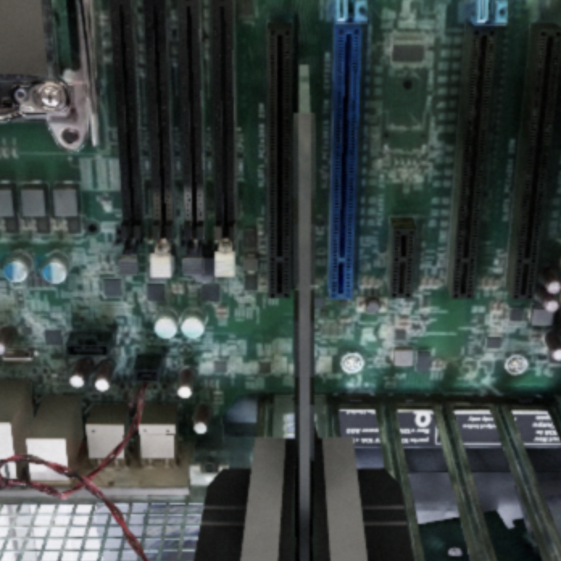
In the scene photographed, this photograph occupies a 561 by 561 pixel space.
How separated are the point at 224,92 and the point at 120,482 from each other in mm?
137

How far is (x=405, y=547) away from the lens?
147 mm

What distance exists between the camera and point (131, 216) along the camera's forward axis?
0.346 m

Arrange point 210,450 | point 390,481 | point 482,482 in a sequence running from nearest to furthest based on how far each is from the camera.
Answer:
point 390,481
point 210,450
point 482,482

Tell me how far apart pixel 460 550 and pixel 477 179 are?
150 mm

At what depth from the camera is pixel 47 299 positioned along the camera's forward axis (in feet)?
1.182

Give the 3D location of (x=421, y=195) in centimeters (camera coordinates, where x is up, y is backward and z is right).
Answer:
(2.8, -34.5, 4.7)

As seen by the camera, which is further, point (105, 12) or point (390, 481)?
point (105, 12)

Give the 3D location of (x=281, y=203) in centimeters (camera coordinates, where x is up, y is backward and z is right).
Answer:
(2.5, -34.2, 0.0)

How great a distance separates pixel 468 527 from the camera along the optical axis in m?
0.306

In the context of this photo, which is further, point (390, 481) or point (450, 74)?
point (450, 74)

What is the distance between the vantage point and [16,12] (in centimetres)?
31.9

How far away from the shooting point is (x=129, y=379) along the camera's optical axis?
37.3 centimetres

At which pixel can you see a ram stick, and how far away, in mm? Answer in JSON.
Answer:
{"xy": [303, 194], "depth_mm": 132}

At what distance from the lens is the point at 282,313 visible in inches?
14.26

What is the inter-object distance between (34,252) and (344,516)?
0.755 ft

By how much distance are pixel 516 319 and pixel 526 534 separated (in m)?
0.095

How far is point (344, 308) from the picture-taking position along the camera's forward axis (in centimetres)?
36.1
